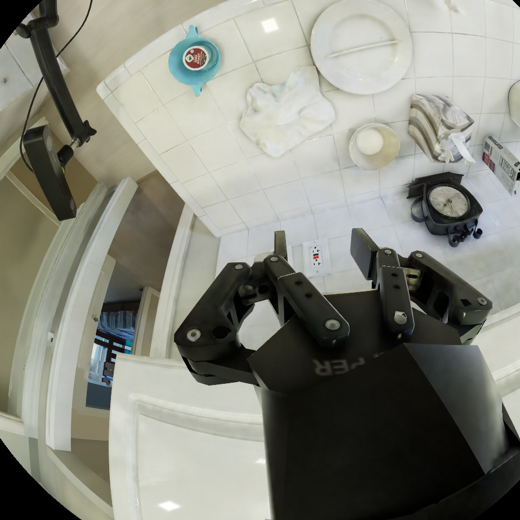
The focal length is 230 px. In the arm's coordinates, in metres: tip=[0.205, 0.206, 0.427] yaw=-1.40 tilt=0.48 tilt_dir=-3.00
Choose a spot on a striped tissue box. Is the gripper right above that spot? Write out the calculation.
Striped tissue box: pixel (430, 130)
Going straight down, the gripper lands at: (287, 84)
Gap right in the picture ≈ 0.296 m
Gap up in the picture ≈ -0.039 m
Picture right, in the arm's axes = (cos(yaw), sin(yaw)) = (cos(-1.40), sin(-1.40)) = (0.170, -0.985)
Picture up, in the arm's axes = (-sin(yaw), cos(yaw)) = (0.985, 0.170)
Move = gap right × picture right + gap up × picture up = 0.296 × (0.170, -0.985) + (-0.039) × (0.985, 0.170) = (0.012, -0.298) m
New position = tip + move = (0.205, 0.206) + (0.012, -0.298) = (0.217, -0.092) m
Length of the move = √(0.012² + (-0.298)²) = 0.298 m
Lined up (within 0.02 m)? 0.298 ≥ 0.02, so no
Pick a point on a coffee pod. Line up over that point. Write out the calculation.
Coffee pod: pixel (199, 53)
Going straight down, the gripper lands at: (287, 84)
Gap right in the picture ≈ -0.156 m
Gap up in the picture ≈ 0.094 m
Picture right, in the arm's axes = (cos(yaw), sin(yaw)) = (cos(-1.40), sin(-1.40)) = (0.170, -0.985)
Picture up, in the arm's axes = (-sin(yaw), cos(yaw)) = (0.985, 0.170)
Move = gap right × picture right + gap up × picture up = -0.156 × (0.170, -0.985) + 0.094 × (0.985, 0.170) = (0.066, 0.170) m
New position = tip + move = (0.205, 0.206) + (0.066, 0.170) = (0.271, 0.376) m
Length of the move = √(0.066² + 0.170²) = 0.182 m
Lined up to begin with (within 0.02 m)? 0.182 ≥ 0.02, so no
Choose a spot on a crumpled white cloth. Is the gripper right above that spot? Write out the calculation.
Crumpled white cloth: pixel (269, 129)
Going straight down, the gripper lands at: (287, 84)
Gap right in the picture ≈ -0.040 m
Gap up in the picture ≈ -0.103 m
Picture right, in the arm's axes = (cos(yaw), sin(yaw)) = (cos(-1.40), sin(-1.40)) = (0.170, -0.985)
Picture up, in the arm's axes = (-sin(yaw), cos(yaw)) = (0.985, 0.170)
Move = gap right × picture right + gap up × picture up = -0.040 × (0.170, -0.985) + (-0.103) × (0.985, 0.170) = (-0.108, 0.022) m
New position = tip + move = (0.205, 0.206) + (-0.108, 0.022) = (0.097, 0.228) m
Length of the move = √((-0.108)² + 0.022²) = 0.110 m
Lined up (within 0.02 m)? 0.110 ≥ 0.02, so no
